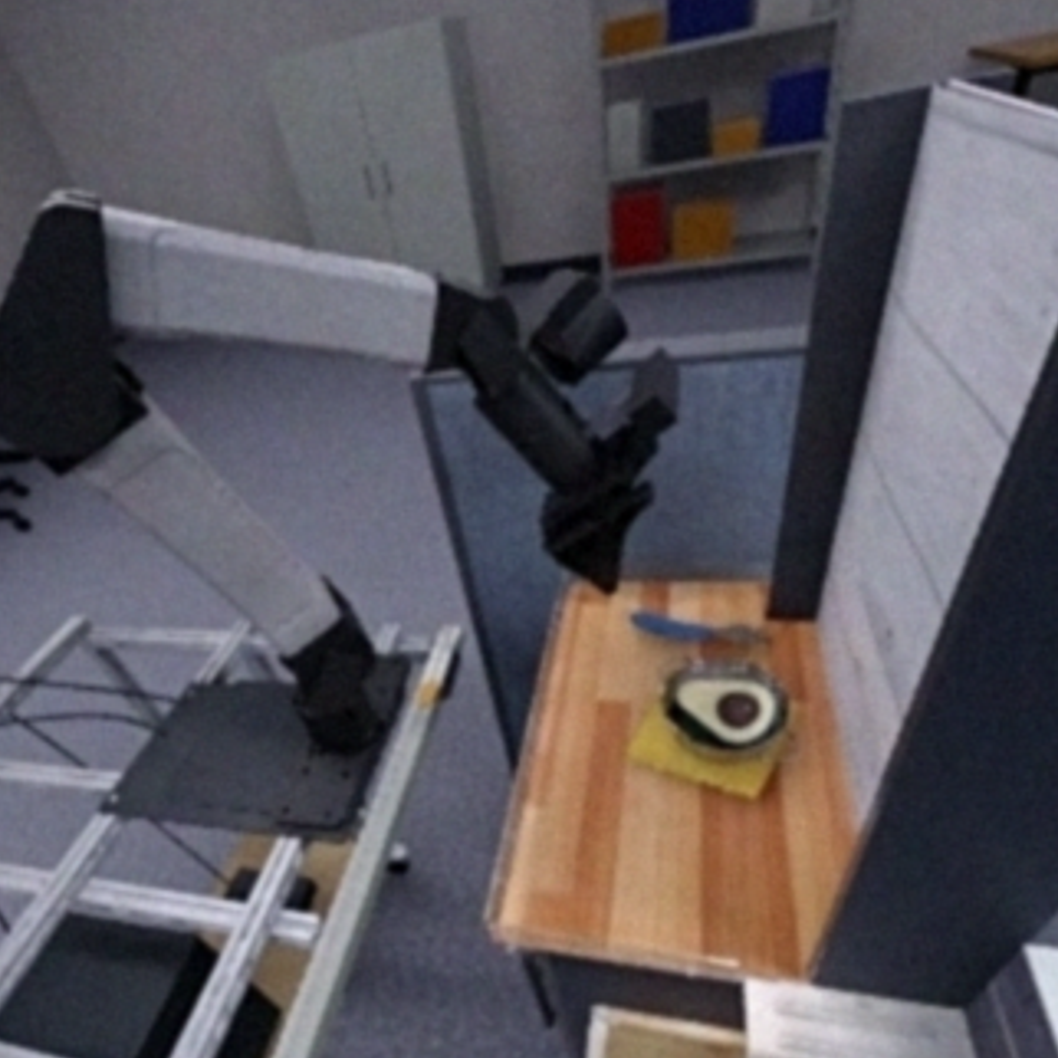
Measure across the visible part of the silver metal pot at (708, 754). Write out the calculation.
True span ≈ 10.0 cm
Edge pixels: (663, 711), (787, 711)
Apparent span = 787 − 663 = 124 px
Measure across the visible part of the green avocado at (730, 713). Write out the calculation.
True span ≈ 7.0 cm
Edge pixels: (690, 713), (778, 713)
Apparent span = 778 − 690 = 88 px
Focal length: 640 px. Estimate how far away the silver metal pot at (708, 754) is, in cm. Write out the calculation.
Distance from the camera = focal length × true span / apparent span = 640 × 10.0 / 124 = 51.6 cm
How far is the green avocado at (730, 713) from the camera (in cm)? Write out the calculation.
Distance from the camera = focal length × true span / apparent span = 640 × 7.0 / 88 = 50.9 cm
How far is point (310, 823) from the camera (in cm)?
54.0
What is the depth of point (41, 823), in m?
1.382
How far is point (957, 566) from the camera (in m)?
0.327
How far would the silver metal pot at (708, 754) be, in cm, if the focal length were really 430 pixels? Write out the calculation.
Distance from the camera = focal length × true span / apparent span = 430 × 10.0 / 124 = 34.7 cm
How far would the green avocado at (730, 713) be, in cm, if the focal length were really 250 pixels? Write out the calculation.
Distance from the camera = focal length × true span / apparent span = 250 × 7.0 / 88 = 19.9 cm
